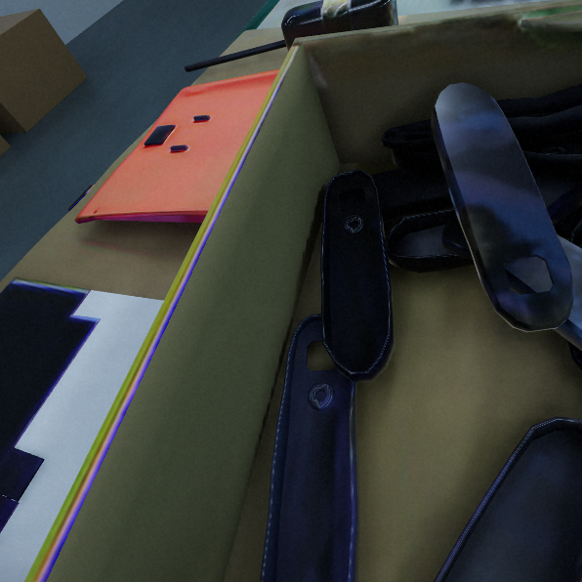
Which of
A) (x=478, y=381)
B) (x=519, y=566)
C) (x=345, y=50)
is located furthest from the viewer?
(x=345, y=50)

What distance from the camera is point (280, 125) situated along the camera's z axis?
0.167 meters

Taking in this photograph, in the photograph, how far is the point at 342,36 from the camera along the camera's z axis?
177mm

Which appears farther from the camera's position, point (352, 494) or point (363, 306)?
point (363, 306)

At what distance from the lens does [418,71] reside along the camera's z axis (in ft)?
0.601

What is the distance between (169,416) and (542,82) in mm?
197

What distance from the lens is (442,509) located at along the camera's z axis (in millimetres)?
141

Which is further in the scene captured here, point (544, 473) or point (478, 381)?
point (478, 381)

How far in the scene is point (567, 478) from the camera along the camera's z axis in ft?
0.434

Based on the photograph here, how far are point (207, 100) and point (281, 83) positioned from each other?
0.571 feet

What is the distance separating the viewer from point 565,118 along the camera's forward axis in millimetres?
159

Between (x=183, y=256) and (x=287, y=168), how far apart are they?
98 millimetres

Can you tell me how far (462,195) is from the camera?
145mm

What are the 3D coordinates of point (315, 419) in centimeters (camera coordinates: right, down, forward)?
(1.0, 4.5, 16.7)

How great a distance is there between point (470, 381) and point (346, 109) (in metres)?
0.140

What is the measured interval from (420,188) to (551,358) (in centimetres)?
9.2

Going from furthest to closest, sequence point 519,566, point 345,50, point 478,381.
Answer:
point 345,50, point 478,381, point 519,566

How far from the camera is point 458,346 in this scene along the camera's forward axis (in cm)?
16.6

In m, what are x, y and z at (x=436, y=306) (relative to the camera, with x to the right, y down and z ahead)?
(0.061, 0.005, 0.178)

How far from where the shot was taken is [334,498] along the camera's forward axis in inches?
5.96

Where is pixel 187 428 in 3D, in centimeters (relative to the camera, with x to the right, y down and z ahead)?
(-2.7, 3.5, 12.5)

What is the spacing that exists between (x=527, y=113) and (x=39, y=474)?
262 mm
